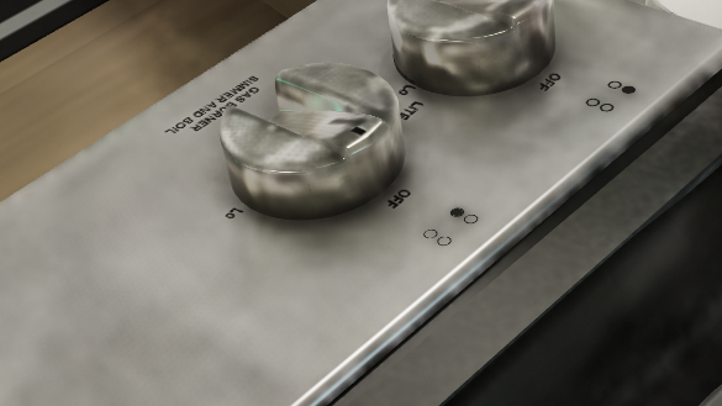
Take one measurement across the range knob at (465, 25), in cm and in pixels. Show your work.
Actual span ≈ 4.9 cm
Edges: (390, 31), (554, 19)
Span in the image = √((554 - 390)² + (31 - 19)²) = 164 px
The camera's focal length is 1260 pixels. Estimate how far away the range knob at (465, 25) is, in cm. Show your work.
Depth = focal length · actual span / span in the image = 1260 · 4.9 / 164 = 37.6 cm
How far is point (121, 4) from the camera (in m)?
1.782
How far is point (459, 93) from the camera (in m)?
0.380
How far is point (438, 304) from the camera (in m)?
0.317
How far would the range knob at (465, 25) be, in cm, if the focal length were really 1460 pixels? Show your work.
Depth = focal length · actual span / span in the image = 1460 · 4.9 / 164 = 43.6 cm
